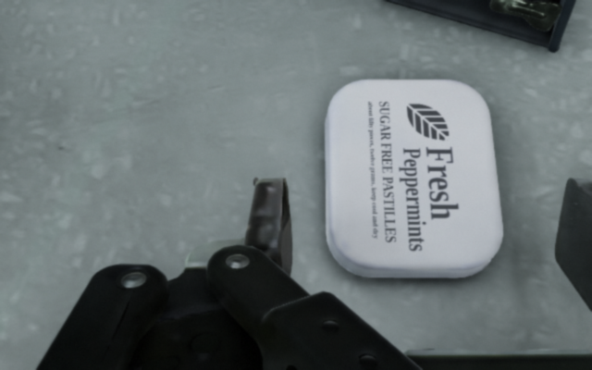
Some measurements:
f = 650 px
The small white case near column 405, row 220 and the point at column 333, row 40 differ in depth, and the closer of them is the small white case near column 405, row 220.
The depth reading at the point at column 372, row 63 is 8.5 inches.
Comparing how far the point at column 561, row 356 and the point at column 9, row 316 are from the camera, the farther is the point at column 9, row 316.
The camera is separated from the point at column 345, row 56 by 8.6 inches.
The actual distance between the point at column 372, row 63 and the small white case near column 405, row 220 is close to 2.4 inches.
